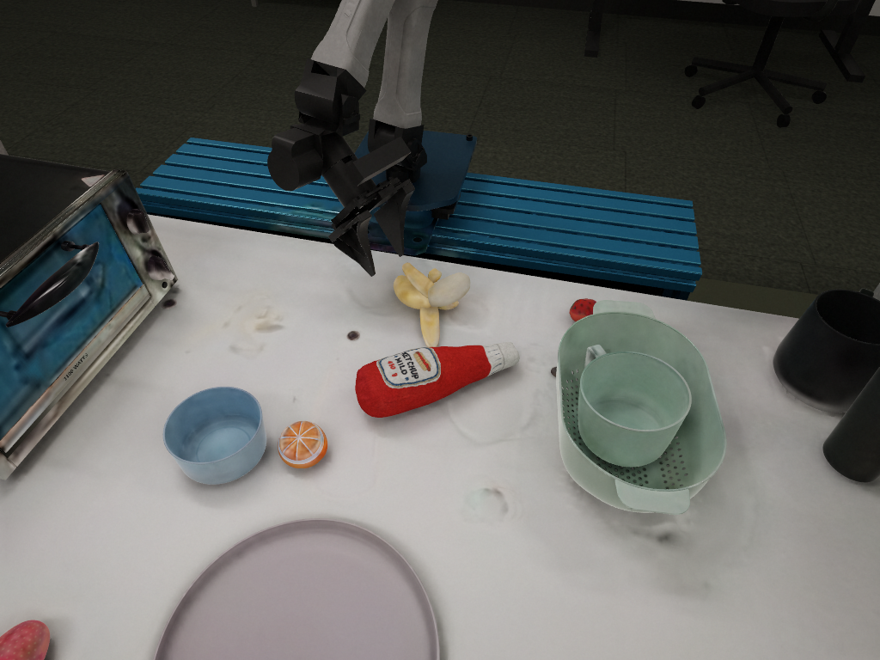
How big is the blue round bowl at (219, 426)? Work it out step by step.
Real span: about 12.1 cm
Opposite edges: (190, 395), (247, 473)
Span in the image = sqrt((247 - 190)^2 + (473 - 395)^2) = 97 px
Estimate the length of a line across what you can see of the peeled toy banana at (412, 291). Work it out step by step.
Real span: about 9.3 cm
Opposite edges: (394, 281), (446, 310)
Span in the image = sqrt((446 - 394)^2 + (310 - 281)^2) = 60 px
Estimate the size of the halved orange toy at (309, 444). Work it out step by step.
Real span: about 5.9 cm
Opposite edges: (277, 444), (327, 444)
Span in the image = 327 - 277 = 50 px
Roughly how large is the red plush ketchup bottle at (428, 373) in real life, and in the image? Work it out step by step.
Real span: about 22.9 cm
Opposite edges: (356, 397), (514, 346)
Span in the image = sqrt((514 - 356)^2 + (397 - 346)^2) = 166 px
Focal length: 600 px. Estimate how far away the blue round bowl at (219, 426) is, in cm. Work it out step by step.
Distance from the camera = focal length * real span / span in the image = 600 * 12.1 / 97 = 74.8 cm
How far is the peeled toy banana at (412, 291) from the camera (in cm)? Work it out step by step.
Distance from the camera = focal length * real span / span in the image = 600 * 9.3 / 60 = 93.0 cm
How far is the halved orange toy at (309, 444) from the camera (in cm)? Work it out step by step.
Distance from the camera = focal length * real span / span in the image = 600 * 5.9 / 50 = 70.8 cm
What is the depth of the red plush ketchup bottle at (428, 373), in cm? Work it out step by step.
Distance from the camera = focal length * real span / span in the image = 600 * 22.9 / 166 = 82.8 cm
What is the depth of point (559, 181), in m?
2.293
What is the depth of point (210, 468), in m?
0.679
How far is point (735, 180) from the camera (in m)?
2.313
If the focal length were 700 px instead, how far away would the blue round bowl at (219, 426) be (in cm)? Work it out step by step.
Distance from the camera = focal length * real span / span in the image = 700 * 12.1 / 97 = 87.3 cm
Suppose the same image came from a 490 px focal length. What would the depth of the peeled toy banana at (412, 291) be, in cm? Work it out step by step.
Distance from the camera = focal length * real span / span in the image = 490 * 9.3 / 60 = 76.0 cm
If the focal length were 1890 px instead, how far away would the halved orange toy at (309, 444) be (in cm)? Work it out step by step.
Distance from the camera = focal length * real span / span in the image = 1890 * 5.9 / 50 = 223.0 cm
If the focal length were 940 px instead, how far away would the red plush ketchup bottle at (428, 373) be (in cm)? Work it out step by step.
Distance from the camera = focal length * real span / span in the image = 940 * 22.9 / 166 = 129.7 cm
